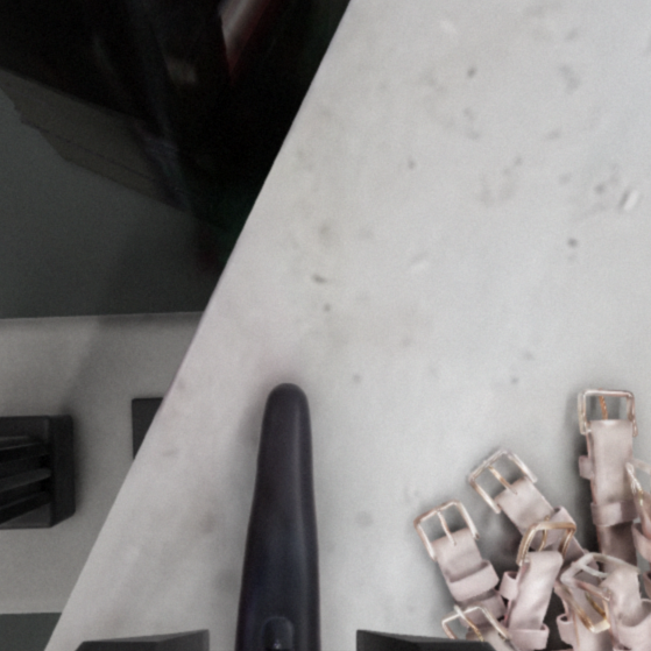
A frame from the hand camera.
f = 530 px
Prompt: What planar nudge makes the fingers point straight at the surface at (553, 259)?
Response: right 13.9 cm and up 16.2 cm

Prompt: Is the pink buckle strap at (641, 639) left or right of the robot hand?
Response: right

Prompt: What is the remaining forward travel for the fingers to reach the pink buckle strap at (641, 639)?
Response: 2.8 cm

